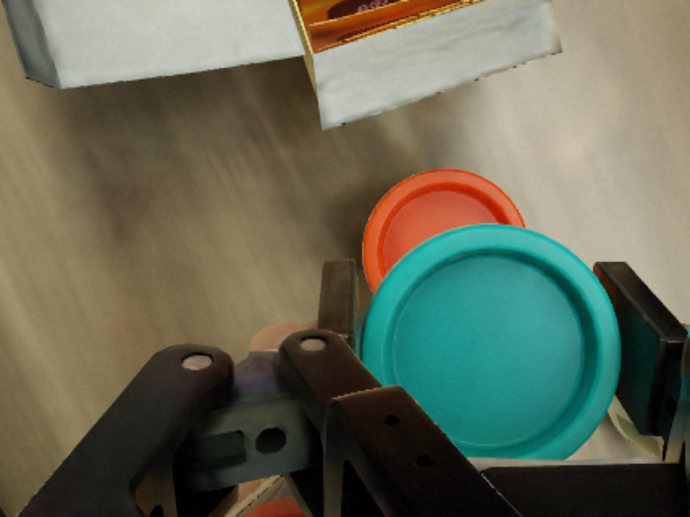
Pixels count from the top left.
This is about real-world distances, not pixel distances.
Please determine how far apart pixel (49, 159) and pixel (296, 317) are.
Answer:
11.0 cm
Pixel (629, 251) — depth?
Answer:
28.4 cm
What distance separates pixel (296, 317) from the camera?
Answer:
28.4 cm
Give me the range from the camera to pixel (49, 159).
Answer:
28.1 cm
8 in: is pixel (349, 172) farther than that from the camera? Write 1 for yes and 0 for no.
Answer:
1
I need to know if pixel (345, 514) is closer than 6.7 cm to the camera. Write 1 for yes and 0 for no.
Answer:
0
